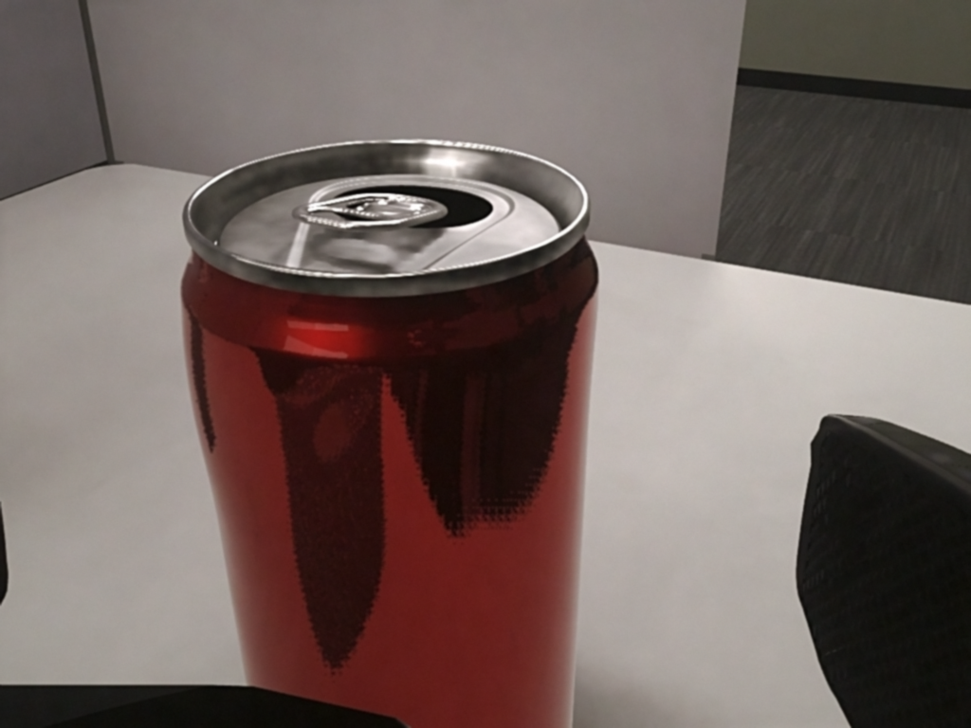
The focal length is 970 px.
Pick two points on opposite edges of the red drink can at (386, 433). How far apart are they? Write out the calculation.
Real size ≈ 5.3 cm
Edge pixels: (197, 433), (587, 433)
Size in the image = 587 - 197 = 390 px
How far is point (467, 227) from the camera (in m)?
0.13
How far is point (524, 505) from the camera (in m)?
0.13
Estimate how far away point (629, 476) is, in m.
0.33
